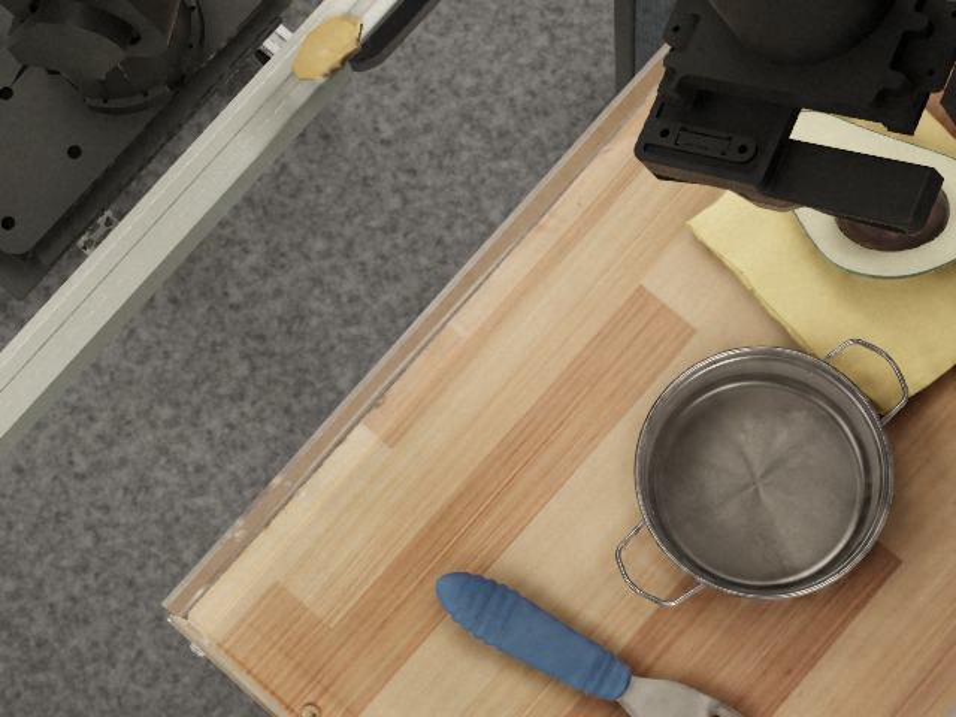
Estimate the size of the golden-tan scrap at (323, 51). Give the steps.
Physical size ≈ 3.5 cm
Edges: (293, 71), (362, 27)
Apparent size = √((362 - 293)² + (71 - 27)²) = 82 px
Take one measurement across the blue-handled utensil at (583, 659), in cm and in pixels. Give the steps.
Physical size ≈ 1.9 cm
Edges: (569, 685), (593, 641)
Apparent size = √((593 - 569)² + (685 - 641)²) = 50 px
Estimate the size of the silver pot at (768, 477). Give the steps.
Physical size ≈ 9.9 cm
Edges: (634, 479), (893, 465)
Apparent size = √((893 - 634)² + (479 - 465)²) = 259 px
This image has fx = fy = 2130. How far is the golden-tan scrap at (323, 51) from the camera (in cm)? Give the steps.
Distance = focal length × physical size / apparent size = 2130 × 3.5 / 82 = 90.9 cm
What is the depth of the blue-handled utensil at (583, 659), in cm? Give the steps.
Distance = focal length × physical size / apparent size = 2130 × 1.9 / 50 = 80.9 cm
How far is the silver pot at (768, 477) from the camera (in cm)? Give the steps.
Distance = focal length × physical size / apparent size = 2130 × 9.9 / 259 = 81.4 cm
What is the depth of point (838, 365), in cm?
84.8
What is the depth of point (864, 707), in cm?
82.5
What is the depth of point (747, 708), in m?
0.83
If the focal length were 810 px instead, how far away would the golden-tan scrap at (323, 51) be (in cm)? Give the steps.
Distance = focal length × physical size / apparent size = 810 × 3.5 / 82 = 34.6 cm
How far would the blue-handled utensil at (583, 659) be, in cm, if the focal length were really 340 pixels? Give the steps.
Distance = focal length × physical size / apparent size = 340 × 1.9 / 50 = 12.9 cm
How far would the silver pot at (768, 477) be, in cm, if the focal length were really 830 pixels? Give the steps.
Distance = focal length × physical size / apparent size = 830 × 9.9 / 259 = 31.7 cm
